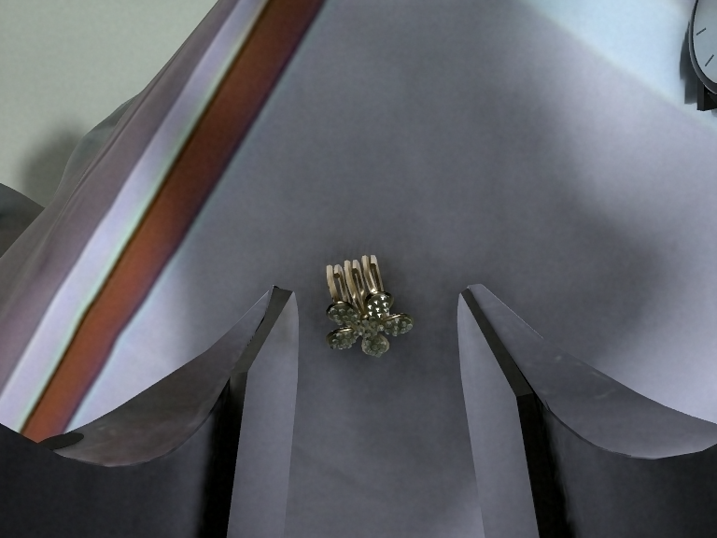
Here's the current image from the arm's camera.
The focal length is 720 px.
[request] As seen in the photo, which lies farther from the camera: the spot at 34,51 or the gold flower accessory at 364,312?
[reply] spot at 34,51
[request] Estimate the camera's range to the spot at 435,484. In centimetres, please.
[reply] 18.8
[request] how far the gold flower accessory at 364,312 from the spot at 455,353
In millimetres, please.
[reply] 30
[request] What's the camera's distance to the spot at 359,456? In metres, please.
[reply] 0.184
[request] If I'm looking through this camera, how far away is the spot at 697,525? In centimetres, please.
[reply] 4.8
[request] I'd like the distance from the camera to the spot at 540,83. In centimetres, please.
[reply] 14.5
